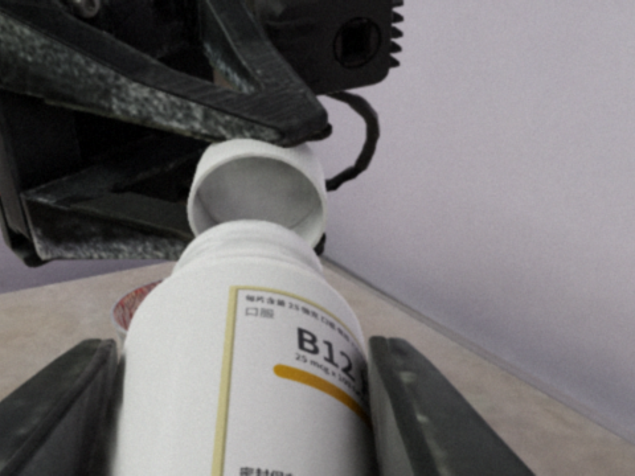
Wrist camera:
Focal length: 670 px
From the look of it, the spot at pixel x=78, y=460 is 6.8cm from the camera.
In this image, the depth of the spot at pixel x=273, y=352 is roughly 7.4cm.
A string stretched from the spot at pixel x=610, y=398 to the spot at pixel x=65, y=288 would measure 53.0cm.
